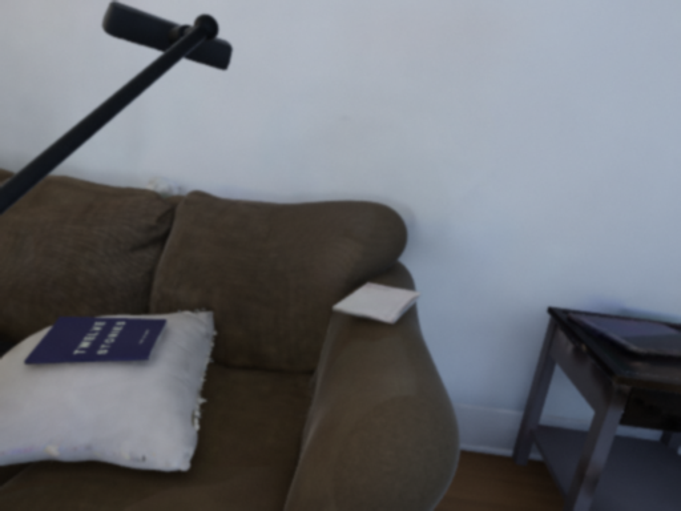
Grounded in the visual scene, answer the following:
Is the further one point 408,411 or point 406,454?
point 408,411

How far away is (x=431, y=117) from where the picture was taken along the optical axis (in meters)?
1.42

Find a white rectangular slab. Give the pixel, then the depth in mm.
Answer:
(374,306), 966 mm

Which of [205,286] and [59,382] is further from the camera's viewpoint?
[205,286]

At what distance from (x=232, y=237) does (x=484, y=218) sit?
821 millimetres

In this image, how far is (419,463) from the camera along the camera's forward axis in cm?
61.5

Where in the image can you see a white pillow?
[111, 423]

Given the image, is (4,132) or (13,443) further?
(4,132)

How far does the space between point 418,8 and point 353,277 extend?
0.83 m

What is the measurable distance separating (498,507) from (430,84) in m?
1.36

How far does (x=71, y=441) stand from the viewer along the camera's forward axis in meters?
0.77

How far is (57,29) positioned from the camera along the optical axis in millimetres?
1401

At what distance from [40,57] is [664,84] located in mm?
1910

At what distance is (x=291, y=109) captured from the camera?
1433 millimetres

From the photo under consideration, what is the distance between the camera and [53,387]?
0.83 m

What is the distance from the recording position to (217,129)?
146.2 centimetres

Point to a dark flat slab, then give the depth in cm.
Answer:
(636, 342), 129.4 cm

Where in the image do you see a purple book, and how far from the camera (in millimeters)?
(127,341), 938 millimeters

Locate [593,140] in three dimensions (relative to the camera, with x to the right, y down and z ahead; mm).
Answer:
(786, -357, 1413)

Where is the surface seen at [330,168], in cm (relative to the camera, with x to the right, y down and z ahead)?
(-3.2, -28.3, 147.8)

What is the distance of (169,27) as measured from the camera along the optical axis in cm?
60.5
